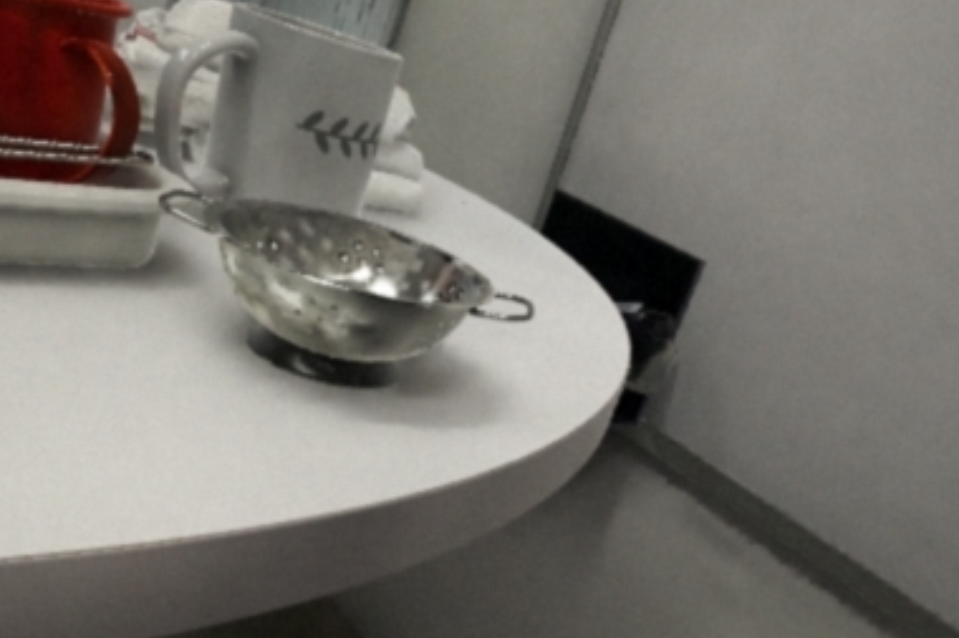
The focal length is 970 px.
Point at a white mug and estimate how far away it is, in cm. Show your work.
Pixel: (283, 99)
Edges: (159, 81), (379, 143)
Apparent span = √((379 - 159)² + (143 - 81)²) = 229 px
True span ≈ 10.4 cm
Distance from the camera = focal length × true span / apparent span = 970 × 10.4 / 229 = 44.1 cm
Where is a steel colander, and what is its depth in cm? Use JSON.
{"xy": [288, 281], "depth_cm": 29.4}
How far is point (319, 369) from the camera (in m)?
0.323
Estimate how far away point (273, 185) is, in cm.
45.5
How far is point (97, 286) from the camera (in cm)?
33.9
